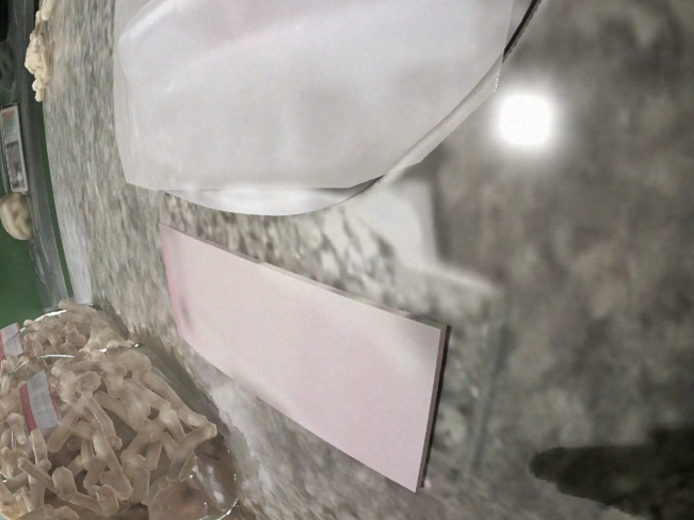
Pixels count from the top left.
What's the distance from my viewpoint to the filled snack bag near (99, 447)? Estimated at 0.306 meters.
Let me know the depth of point (186, 242). Approximately 0.298 meters.
Point (307, 370): more than 0.2 meters from the lens or not? yes
Looking at this photo, what's the depth of point (4, 493)? Roughly 0.236 meters from the viewpoint.
Now determine: point (295, 368) or point (399, 417), which is farther from the camera? Probably point (295, 368).
Now find how far point (186, 242) is from the filled snack bag near (99, 447). I'd say 0.186 meters.
Not the pixel distance, the real one: how far is point (4, 493) from point (399, 417)? 0.299 meters
